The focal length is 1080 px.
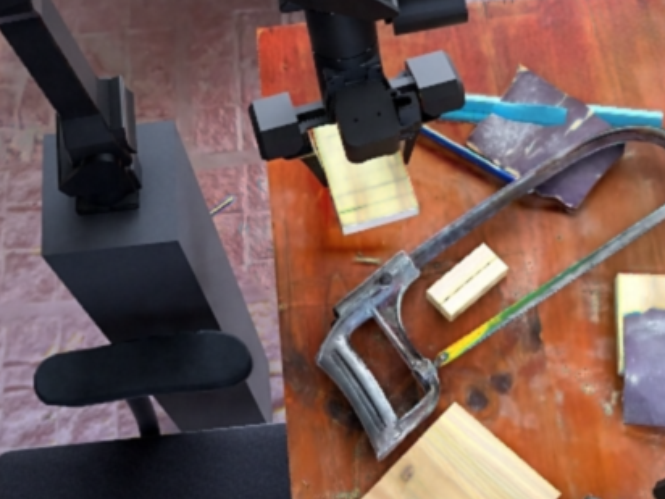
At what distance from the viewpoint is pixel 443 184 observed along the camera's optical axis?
1085 millimetres

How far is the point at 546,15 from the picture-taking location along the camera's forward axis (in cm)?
115.6

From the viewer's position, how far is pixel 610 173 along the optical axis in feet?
3.535

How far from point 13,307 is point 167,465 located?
0.736 metres

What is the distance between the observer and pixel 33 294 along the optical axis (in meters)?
1.991

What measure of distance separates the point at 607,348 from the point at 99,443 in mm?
705

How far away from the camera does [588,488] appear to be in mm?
956

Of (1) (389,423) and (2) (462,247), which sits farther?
(2) (462,247)

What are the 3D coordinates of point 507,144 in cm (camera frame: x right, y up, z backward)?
(17.6, 10.5, -109.0)

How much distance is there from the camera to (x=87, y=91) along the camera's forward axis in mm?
921

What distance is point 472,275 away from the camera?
3.360 ft

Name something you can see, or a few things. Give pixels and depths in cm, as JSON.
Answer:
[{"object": "square pale wood board", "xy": [467, 490], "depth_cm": 94.3}, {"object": "small pale wood block", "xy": [444, 296], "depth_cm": 101.7}, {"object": "grey metal hacksaw", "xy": [336, 351], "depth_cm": 99.5}, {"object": "worn purple sandpaper", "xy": [543, 142], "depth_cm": 109.2}, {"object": "blue ruler", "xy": [480, 104], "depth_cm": 111.5}]

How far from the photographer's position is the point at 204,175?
206.7 centimetres

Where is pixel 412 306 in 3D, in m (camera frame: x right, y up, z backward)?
(0.076, -0.054, -1.035)

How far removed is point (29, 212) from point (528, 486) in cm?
137.6

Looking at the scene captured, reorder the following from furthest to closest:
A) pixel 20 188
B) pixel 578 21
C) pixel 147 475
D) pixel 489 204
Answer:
1. pixel 20 188
2. pixel 147 475
3. pixel 578 21
4. pixel 489 204

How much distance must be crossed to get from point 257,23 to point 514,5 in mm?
1109

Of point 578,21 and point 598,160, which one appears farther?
point 578,21
